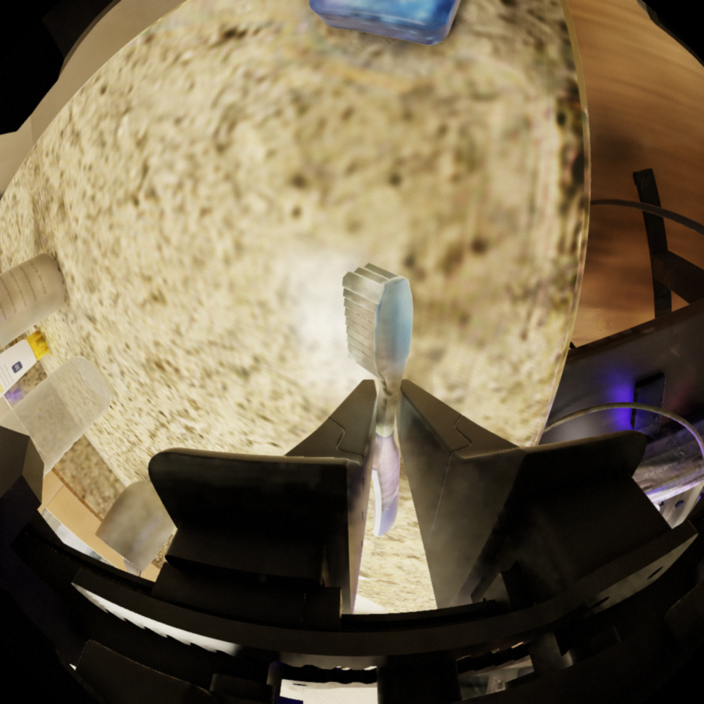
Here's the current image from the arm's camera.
Prompt: Between the point at (9, 449) and the clear bottle located at (58, 398), how much farther out is the latter? (in millimeters) Reply in plain English.
Response: 147 millimeters behind.

Prompt: Could you tell me how far apart the clear bottle located at (58, 398) and the point at (27, 317) really are? (in millimeters) Reply in plain English.
Response: That's roughly 70 millimeters.

Prompt: From the grey metal cup located at (137, 538), how far is the point at (650, 433)? (in millimeters) Reply in plain English.
Response: ~587 millimeters

Prompt: distance from camera to the grey metal cup located at (137, 538)? (in millimeters) Reply in plain English.
Response: Close to 265 millimeters.

